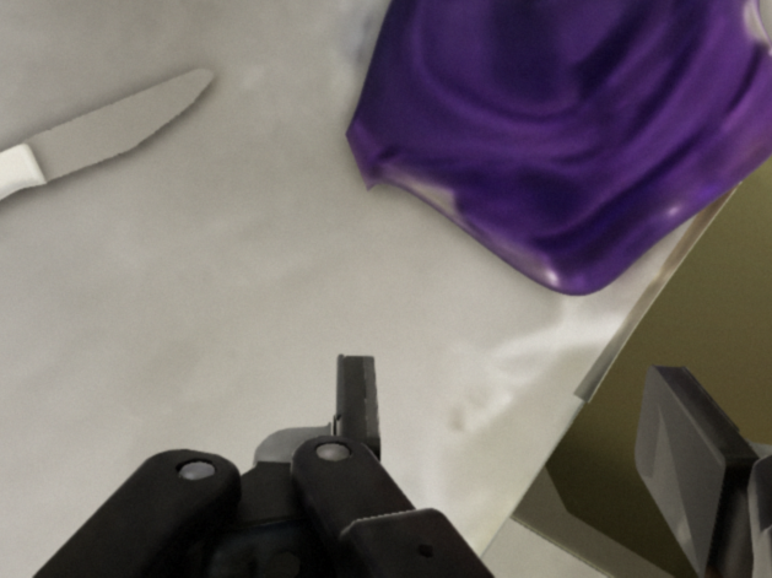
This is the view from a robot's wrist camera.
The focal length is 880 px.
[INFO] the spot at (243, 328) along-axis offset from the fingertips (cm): 19.6
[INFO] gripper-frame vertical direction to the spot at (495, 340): down
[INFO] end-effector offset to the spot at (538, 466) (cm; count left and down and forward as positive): -5.1, +11.9, +18.4
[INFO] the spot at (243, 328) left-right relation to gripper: left
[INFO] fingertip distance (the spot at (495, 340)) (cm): 20.5
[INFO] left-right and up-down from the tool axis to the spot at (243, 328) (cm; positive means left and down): +7.7, +6.1
